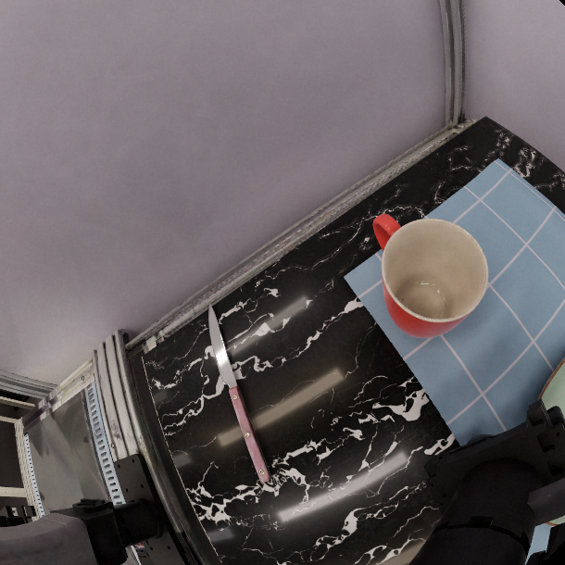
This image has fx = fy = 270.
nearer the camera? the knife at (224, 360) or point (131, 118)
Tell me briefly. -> Point (131, 118) is closest.
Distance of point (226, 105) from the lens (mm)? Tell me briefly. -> Close to 243mm.
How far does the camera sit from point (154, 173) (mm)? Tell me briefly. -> Around 264mm.
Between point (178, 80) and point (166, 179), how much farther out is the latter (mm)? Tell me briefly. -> Roughly 79mm farther from the camera.
